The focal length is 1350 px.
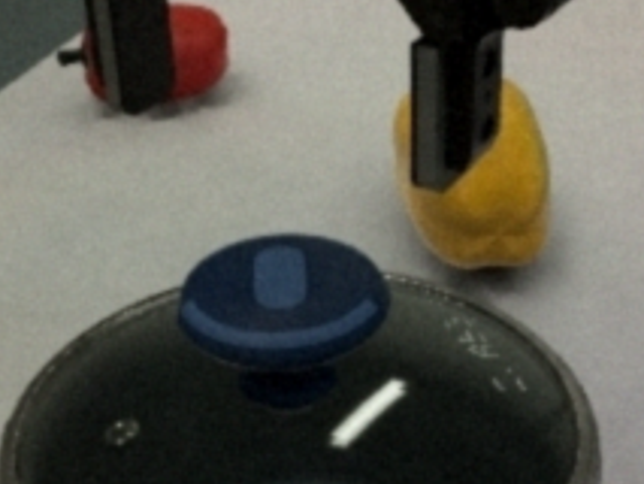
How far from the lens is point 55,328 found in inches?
23.79

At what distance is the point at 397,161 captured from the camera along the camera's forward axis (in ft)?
2.133

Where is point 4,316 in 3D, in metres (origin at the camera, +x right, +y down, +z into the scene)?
(-0.148, 0.034, 0.615)

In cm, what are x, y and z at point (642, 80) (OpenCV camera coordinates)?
(18.3, -9.3, 79.8)

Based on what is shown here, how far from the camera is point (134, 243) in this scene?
0.667 meters

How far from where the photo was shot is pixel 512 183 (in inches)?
23.24

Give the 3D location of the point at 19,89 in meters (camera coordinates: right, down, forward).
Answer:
(-0.192, -0.097, 0.841)

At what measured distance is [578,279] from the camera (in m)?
0.619

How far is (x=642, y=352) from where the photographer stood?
569 mm

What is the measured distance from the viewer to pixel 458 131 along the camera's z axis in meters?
0.307

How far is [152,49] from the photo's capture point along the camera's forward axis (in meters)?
0.359

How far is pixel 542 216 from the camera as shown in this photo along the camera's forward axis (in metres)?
0.602
